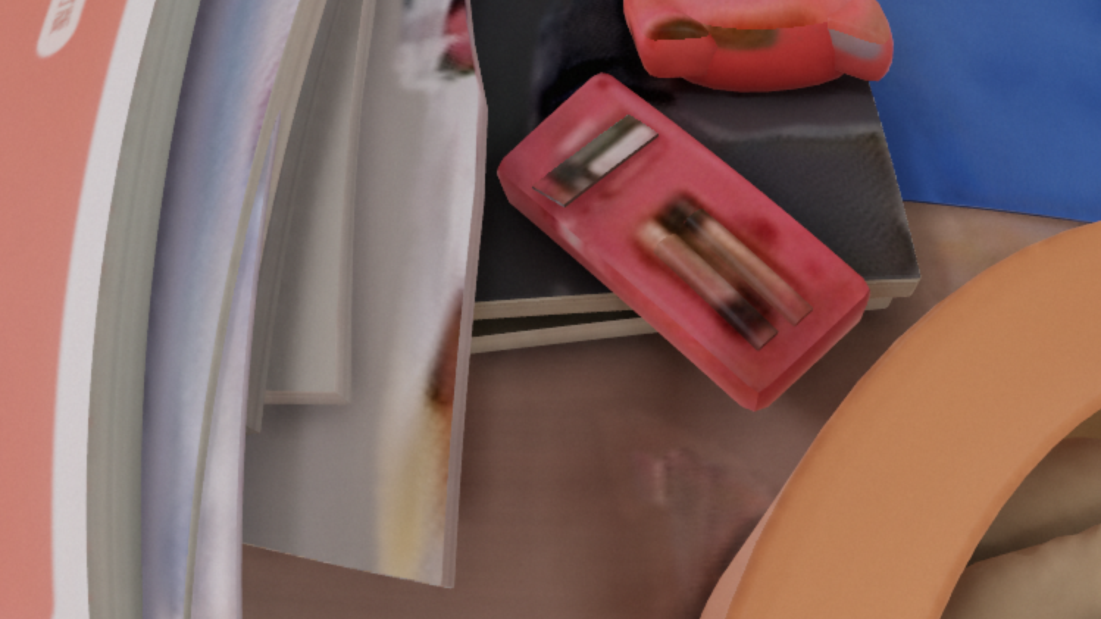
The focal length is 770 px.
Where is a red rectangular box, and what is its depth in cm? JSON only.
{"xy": [744, 321], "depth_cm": 18.3}
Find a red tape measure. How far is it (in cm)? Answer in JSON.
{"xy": [706, 22], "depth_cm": 20.8}
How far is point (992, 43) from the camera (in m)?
0.268
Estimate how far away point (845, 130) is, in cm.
22.5
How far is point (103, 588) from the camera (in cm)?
10.0
